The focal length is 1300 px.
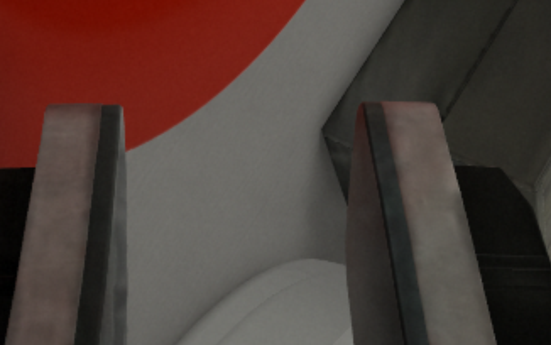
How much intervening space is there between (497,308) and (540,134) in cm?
38.4

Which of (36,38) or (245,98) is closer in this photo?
(36,38)

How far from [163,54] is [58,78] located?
4.2 centimetres

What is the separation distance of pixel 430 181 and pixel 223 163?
337 mm

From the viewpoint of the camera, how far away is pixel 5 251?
0.10 m

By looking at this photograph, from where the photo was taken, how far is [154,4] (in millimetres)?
323

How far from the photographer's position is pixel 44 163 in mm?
104

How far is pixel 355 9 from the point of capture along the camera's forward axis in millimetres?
481

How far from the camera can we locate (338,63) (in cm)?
48.7

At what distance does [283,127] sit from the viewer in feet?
1.53

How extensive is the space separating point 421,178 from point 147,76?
228 mm

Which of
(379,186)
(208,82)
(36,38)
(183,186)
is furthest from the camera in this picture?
(183,186)

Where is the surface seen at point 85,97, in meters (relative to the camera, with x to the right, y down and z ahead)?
(-0.045, -0.018, 0.304)

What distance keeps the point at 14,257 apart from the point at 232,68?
0.847ft

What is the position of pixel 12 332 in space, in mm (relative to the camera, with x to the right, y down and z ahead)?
(-18, 11, 90)

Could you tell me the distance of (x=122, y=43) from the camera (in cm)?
31.4

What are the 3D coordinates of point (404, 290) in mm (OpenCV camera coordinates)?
(9, 8, 94)

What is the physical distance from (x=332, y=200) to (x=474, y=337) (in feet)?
1.46

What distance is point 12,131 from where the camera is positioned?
283 millimetres

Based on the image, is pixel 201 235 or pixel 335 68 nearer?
pixel 201 235

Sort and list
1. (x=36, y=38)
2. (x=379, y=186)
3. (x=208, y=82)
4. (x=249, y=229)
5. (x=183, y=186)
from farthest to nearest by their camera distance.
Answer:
1. (x=249, y=229)
2. (x=183, y=186)
3. (x=208, y=82)
4. (x=36, y=38)
5. (x=379, y=186)

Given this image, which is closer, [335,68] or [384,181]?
[384,181]

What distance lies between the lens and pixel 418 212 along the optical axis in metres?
0.10
